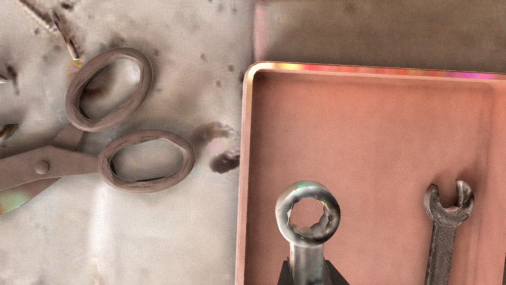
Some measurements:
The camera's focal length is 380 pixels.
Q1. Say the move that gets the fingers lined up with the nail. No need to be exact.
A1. Left: 0.09 m, then up: 0.06 m

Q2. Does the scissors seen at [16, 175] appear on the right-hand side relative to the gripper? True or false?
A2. False

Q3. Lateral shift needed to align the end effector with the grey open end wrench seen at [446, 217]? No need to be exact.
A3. Right: 0.07 m

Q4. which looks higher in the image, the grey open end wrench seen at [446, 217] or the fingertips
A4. The grey open end wrench seen at [446, 217]

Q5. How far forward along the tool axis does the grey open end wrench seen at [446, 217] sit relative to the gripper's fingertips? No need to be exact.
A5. 0.05 m

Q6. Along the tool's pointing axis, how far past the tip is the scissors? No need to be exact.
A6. 0.04 m

